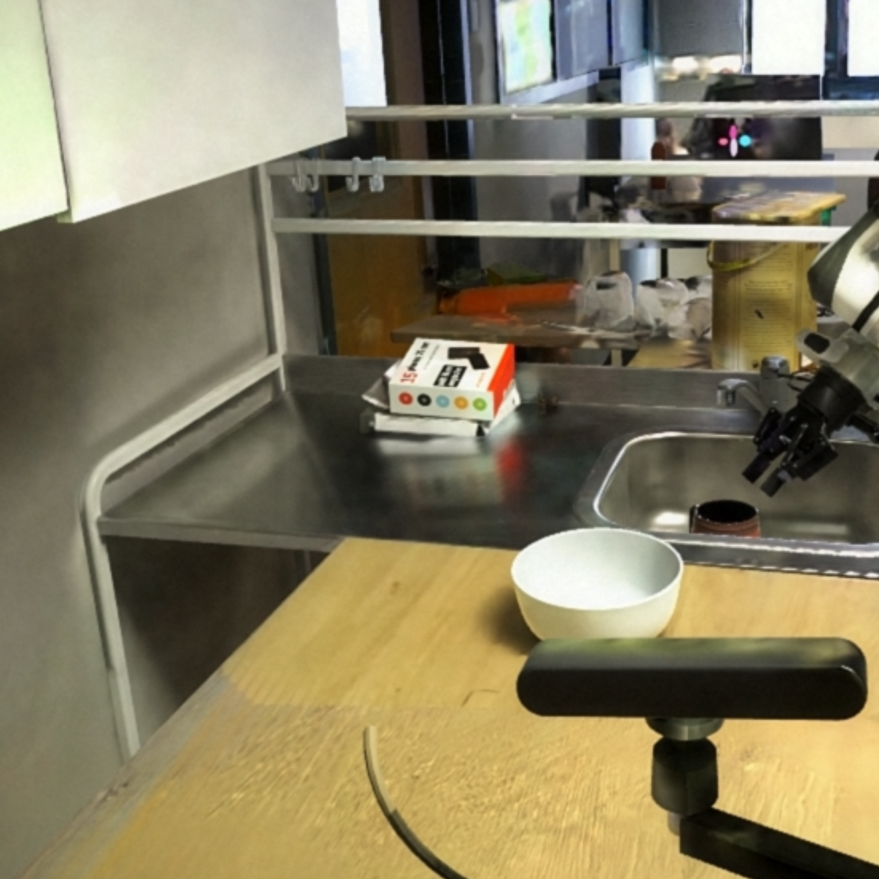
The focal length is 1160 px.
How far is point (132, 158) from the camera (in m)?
1.080
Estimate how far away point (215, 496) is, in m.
1.580
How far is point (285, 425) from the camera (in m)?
1.845
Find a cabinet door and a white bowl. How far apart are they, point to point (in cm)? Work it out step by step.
Cabinet door: at (210, 77), depth ≈ 121.1 cm
White bowl: at (645, 572), depth ≈ 125.6 cm
Difference across the image ≈ 69.8 cm
Depth difference = 125.6 - 121.1 = 4.5 cm
Straight-line distance = √(difference across the image² + depth difference²) = √(69.8² + 4.5²) = 69.9 cm
